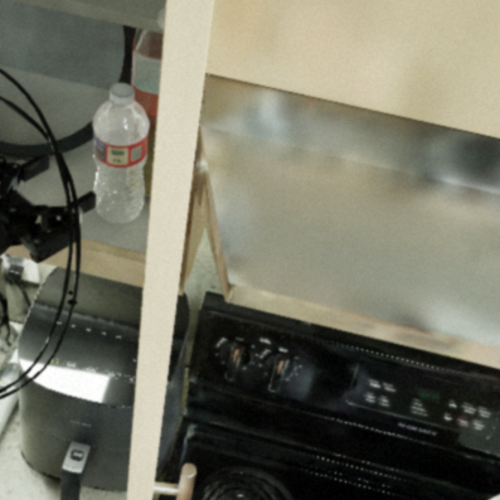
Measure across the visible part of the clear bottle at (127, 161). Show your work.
Real size ≈ 6.1 cm
Edges: (94, 161), (146, 161)
Apparent size = 146 - 94 = 52 px
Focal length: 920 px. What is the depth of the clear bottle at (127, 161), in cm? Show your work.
Distance = focal length · real size / apparent size = 920 · 6.1 / 52 = 107.9 cm
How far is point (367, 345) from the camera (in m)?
1.44
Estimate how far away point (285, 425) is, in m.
1.61
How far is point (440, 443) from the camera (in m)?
1.51
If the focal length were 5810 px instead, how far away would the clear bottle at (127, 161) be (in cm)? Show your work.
Distance = focal length · real size / apparent size = 5810 · 6.1 / 52 = 681.6 cm
